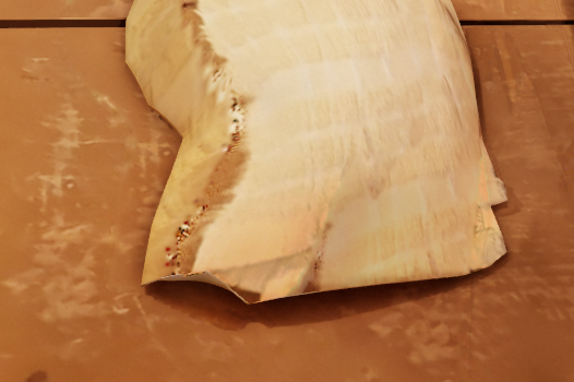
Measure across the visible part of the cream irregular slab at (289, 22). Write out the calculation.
Physical size ~ 15.4 cm
Edges: (125, 34), (454, 11)
Size in the image = sqrt((454 - 125)**2 + (34 - 11)**2) = 330 px
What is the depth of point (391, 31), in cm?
30.7
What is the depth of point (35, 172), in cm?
29.6
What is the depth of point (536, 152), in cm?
34.1
